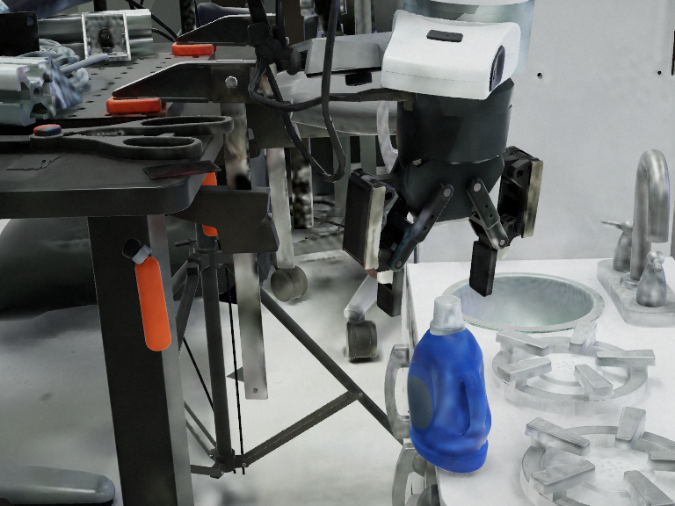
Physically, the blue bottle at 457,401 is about 10.2cm in length.
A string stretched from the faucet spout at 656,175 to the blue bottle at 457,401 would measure 34.5cm.
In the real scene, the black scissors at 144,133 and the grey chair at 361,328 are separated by 135.1cm, point to point.
